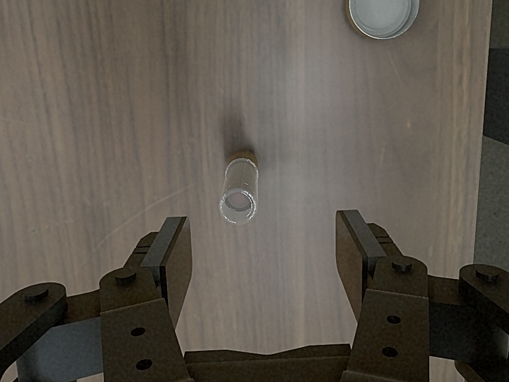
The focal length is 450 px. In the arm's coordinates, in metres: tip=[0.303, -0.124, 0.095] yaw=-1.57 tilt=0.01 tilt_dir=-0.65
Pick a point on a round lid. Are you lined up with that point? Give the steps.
Round lid: pixel (368, 4)
Going straight down, the gripper lands at: (260, 157)
Error right in the picture ~ 0.063 m
Error up in the picture ~ 0.088 m
Picture right, in the arm's axes = (cos(yaw), sin(yaw)) = (cos(-1.57), sin(-1.57)) = (0.001, -1.000)
Picture up, in the arm's axes = (-sin(yaw), cos(yaw)) = (1.000, 0.001)
Move = error right * picture right + error up * picture up = 0.063 * (0.001, -1.000) + 0.088 * (1.000, 0.001) = (0.088, -0.063) m
Target = tip + move = (0.303, -0.124) + (0.088, -0.063) = (0.391, -0.187) m
Length of the move = sqrt(0.088**2 + (-0.063)**2) = 0.108 m
Lined up (within 0.02 m)? 0.108 >= 0.02, so no
